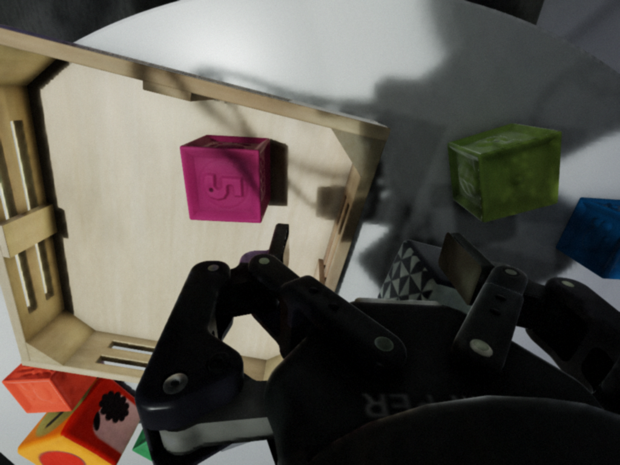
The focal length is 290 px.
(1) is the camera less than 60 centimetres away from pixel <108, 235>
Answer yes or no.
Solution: Yes.
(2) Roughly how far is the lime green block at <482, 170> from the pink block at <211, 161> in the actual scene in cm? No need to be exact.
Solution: 19 centimetres.
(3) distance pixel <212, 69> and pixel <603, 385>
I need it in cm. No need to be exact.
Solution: 27 centimetres.
